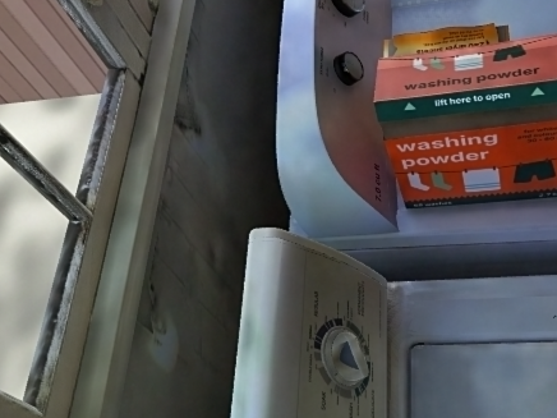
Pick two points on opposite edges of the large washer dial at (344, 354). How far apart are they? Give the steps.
Actual span: about 6.4 cm
Opposite edges: (338, 329), (352, 384)
Span in the image = sqrt((352 - 338)^2 + (384 - 329)^2) = 57 px
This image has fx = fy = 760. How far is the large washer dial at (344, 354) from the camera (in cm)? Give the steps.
Depth = focal length * actual span / span in the image = 760 * 6.4 / 57 = 85.3 cm
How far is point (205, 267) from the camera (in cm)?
127.4
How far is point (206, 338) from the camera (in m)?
1.253
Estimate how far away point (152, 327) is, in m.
1.069
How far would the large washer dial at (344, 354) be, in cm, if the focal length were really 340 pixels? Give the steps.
Depth = focal length * actual span / span in the image = 340 * 6.4 / 57 = 38.2 cm
